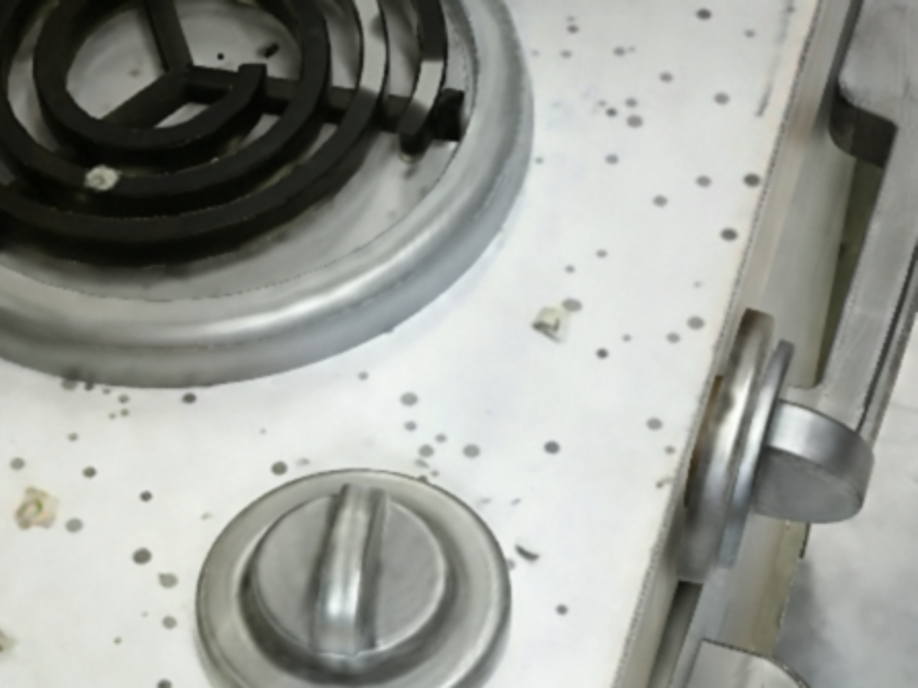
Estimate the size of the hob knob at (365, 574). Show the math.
True span ~ 3.4 cm
Opposite edges: (260, 628), (439, 538)
Apparent span = sqrt((439 - 260)**2 + (628 - 538)**2) = 200 px
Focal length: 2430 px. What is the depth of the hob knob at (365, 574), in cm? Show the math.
Depth = focal length * true span / apparent span = 2430 * 3.4 / 200 = 41.3 cm
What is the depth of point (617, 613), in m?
0.413
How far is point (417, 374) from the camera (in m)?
0.444
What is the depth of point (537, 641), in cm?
41.0
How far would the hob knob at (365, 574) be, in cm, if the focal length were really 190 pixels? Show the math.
Depth = focal length * true span / apparent span = 190 * 3.4 / 200 = 3.2 cm
